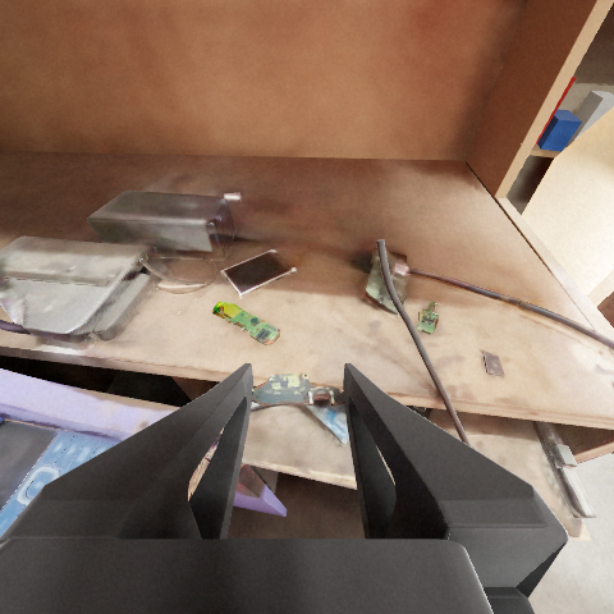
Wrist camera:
Please find the distance between the power brick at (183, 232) and the gripper's fingertips. (in mm) 196
Please find the distance between the flat metal case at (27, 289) and the gripper's fingertips. (in mm) 237
Please find the distance between the black screen and the gripper's fingertips. (in mm) 147
